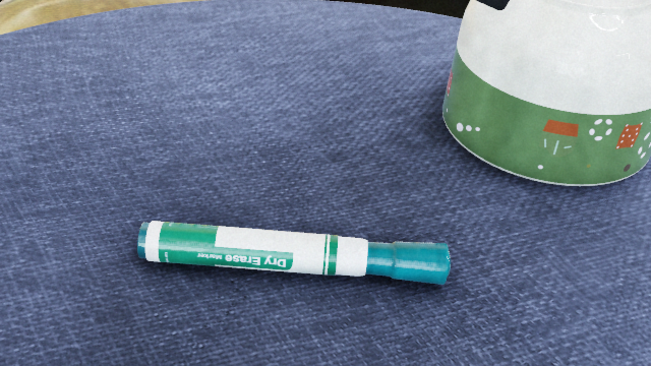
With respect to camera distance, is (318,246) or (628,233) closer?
(318,246)

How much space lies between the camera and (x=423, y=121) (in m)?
0.435

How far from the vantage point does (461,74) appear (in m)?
0.405

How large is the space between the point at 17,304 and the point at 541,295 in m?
0.219

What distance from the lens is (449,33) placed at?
1.740ft

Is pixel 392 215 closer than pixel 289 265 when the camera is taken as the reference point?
No

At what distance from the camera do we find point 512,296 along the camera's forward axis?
32.6 centimetres

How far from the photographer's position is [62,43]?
0.481m

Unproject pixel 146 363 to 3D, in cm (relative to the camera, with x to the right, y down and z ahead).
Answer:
(-6.7, 6.8, 28.5)

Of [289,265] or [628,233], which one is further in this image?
[628,233]

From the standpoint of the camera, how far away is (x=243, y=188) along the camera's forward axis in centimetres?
37.4

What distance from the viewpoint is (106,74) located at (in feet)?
1.486

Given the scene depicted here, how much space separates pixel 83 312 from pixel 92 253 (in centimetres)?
3.5

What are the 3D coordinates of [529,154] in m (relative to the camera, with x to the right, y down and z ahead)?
(0.104, -0.015, 0.386)

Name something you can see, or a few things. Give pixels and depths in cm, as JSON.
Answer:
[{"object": "marker", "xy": [203, 252], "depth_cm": 31.8}]

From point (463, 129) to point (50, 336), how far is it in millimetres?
234

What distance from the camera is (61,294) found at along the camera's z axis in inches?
12.19

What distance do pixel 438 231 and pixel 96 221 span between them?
6.28 inches
